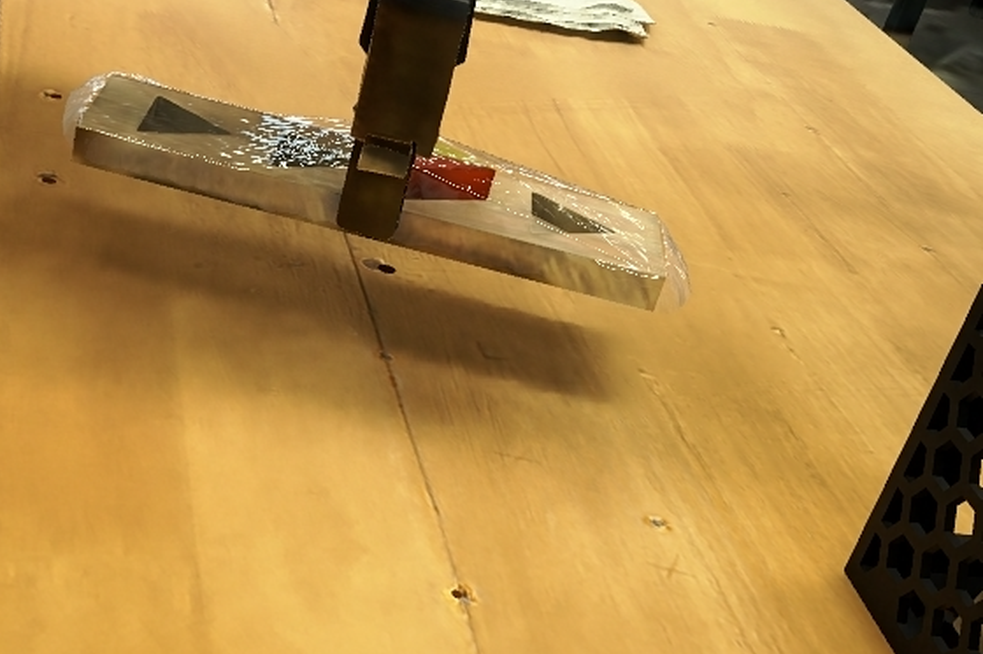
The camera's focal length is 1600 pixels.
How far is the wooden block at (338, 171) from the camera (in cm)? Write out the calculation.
Physical span ≈ 22.9 cm
Endpoints: (68, 99), (685, 263)
Span in the image = sqrt((685 - 68)^2 + (263 - 99)^2) = 638 px
Distance = focal length * physical span / span in the image = 1600 * 22.9 / 638 = 57.4 cm
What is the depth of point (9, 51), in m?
0.741
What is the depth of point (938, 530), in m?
0.473
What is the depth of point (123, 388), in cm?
52.1
